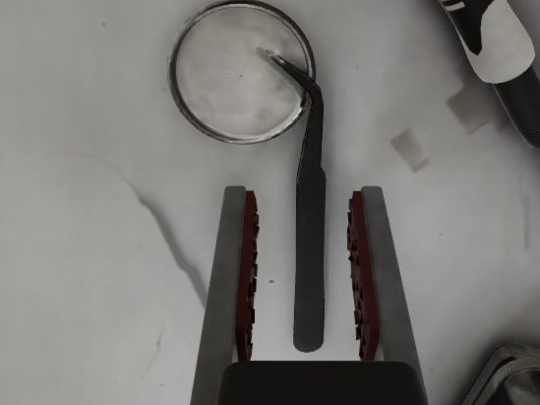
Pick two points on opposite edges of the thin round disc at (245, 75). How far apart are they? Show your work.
Real span ≈ 4.0 cm
Endpoints: (188, 18), (294, 124)
Span in pixels = sqrt((294 - 188)^2 + (124 - 18)^2) = 150 px
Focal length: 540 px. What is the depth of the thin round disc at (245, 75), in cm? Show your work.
Distance from the camera = focal length * real span / span in pixels = 540 * 4.0 / 150 = 14.4 cm
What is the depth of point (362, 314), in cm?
11.7
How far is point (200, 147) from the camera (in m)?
0.157
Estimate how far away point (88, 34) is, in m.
0.145
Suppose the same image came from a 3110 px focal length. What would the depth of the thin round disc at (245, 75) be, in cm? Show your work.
Distance from the camera = focal length * real span / span in pixels = 3110 * 4.0 / 150 = 82.9 cm
